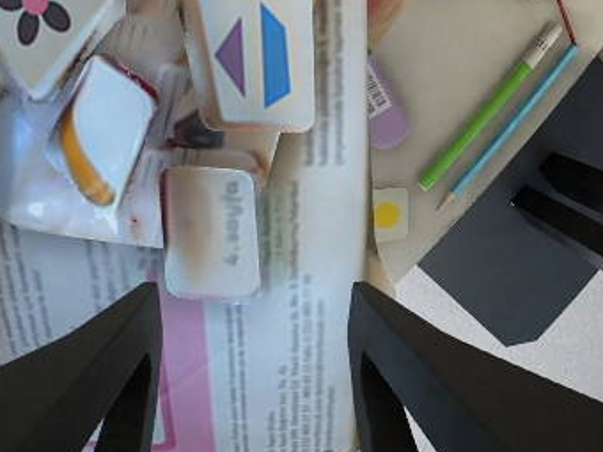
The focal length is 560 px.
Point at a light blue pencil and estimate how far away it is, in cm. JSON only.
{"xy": [552, 73], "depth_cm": 35.9}
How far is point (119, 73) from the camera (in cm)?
13.1
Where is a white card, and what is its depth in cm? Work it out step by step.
Position in the image: (199, 217)
Opposite edges: (163, 238), (257, 231)
Span in pixels = sqrt((257 - 163)**2 + (238 - 231)**2) = 94 px
True span ~ 2.4 cm
Distance = focal length * true span / span in pixels = 560 * 2.4 / 94 = 14.3 cm
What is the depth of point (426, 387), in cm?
6.4
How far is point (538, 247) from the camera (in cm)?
112.5
